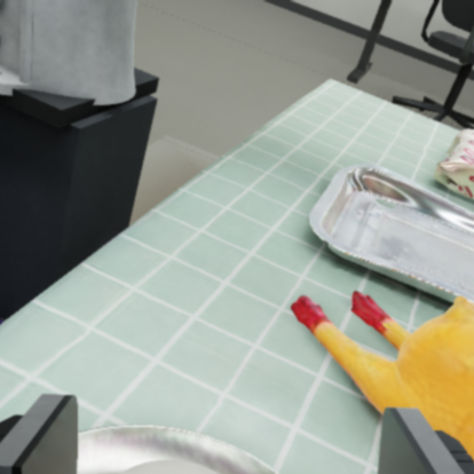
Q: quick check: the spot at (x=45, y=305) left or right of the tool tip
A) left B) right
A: A
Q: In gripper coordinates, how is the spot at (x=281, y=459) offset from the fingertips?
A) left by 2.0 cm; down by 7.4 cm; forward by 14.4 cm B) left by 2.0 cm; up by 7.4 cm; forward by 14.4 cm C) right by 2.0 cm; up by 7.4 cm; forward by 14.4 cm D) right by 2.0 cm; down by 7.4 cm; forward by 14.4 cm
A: D
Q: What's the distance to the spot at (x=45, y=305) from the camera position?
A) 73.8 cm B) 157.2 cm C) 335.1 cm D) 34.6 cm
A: D
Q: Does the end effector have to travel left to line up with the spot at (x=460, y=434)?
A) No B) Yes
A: A
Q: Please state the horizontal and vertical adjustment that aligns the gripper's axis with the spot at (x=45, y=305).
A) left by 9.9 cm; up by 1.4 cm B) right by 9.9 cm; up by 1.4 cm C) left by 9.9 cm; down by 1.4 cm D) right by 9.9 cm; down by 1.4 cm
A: C
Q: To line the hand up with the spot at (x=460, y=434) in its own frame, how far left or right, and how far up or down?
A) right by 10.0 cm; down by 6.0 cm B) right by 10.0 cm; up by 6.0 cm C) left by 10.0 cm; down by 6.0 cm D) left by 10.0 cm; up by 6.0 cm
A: A
